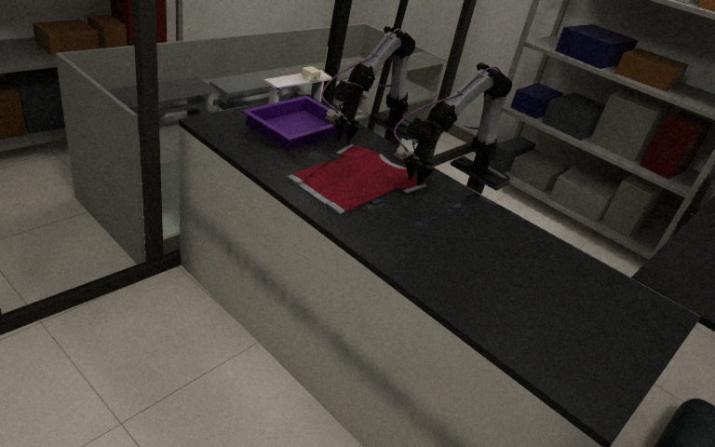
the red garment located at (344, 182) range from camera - 6.5 ft
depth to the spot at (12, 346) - 6.7 ft
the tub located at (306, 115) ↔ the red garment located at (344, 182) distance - 1.8 ft
